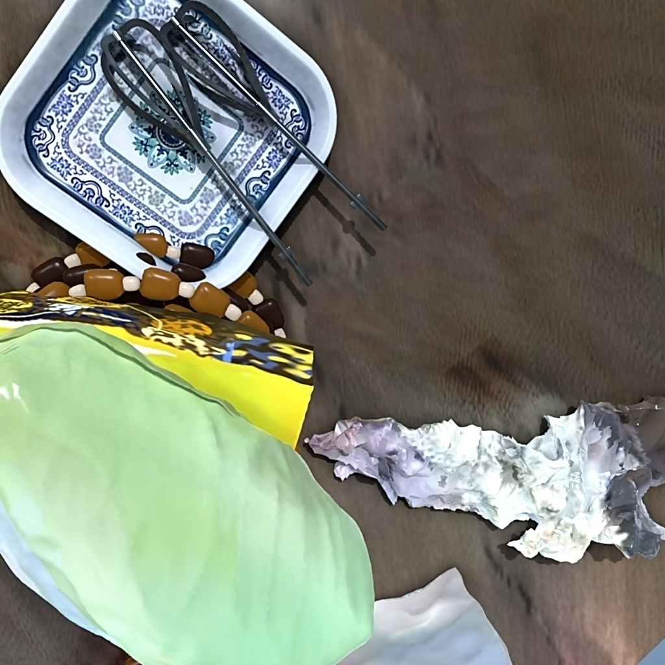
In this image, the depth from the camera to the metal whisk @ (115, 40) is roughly 348 millimetres.
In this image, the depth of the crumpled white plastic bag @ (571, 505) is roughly 445 millimetres.
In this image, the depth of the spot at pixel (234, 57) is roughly 372 millimetres.
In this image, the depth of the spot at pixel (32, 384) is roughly 249 millimetres.
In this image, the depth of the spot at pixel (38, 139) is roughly 364 millimetres.
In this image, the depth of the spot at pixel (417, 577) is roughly 466 millimetres.
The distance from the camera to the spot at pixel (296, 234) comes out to 405 millimetres.
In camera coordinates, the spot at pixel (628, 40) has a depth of 419 millimetres.
